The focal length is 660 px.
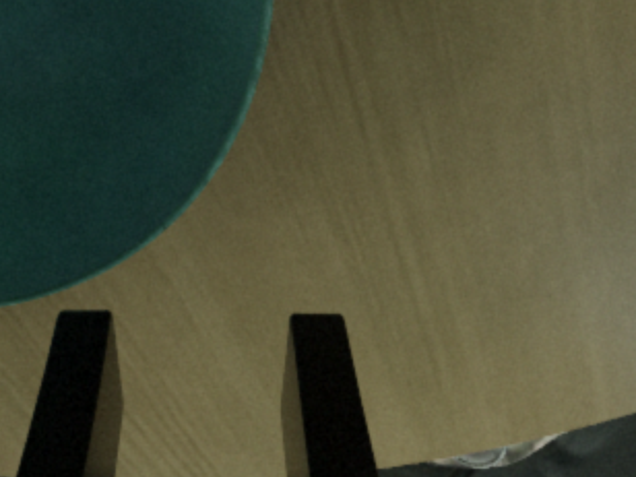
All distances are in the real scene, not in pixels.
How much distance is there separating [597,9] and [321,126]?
8.8cm

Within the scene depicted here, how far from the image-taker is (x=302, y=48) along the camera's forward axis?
0.202m

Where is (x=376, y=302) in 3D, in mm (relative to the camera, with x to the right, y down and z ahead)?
(23, 25, 278)

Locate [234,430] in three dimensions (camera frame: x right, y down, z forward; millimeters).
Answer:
(-41, 91, 324)

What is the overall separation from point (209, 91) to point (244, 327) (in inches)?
5.74

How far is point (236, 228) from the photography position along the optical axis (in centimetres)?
24.4

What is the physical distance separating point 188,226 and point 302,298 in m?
0.058

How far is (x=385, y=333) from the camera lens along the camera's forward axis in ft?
0.953

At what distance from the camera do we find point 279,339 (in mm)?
286

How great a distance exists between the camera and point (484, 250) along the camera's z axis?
0.874ft

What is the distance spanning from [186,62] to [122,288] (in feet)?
0.393

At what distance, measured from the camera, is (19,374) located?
281 millimetres

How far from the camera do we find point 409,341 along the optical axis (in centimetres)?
29.6

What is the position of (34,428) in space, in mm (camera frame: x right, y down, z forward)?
(-31, 21, 71)

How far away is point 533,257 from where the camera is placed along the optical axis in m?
0.272

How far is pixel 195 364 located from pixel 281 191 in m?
0.099

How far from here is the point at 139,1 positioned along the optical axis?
174 millimetres

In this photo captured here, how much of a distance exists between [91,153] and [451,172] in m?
0.124
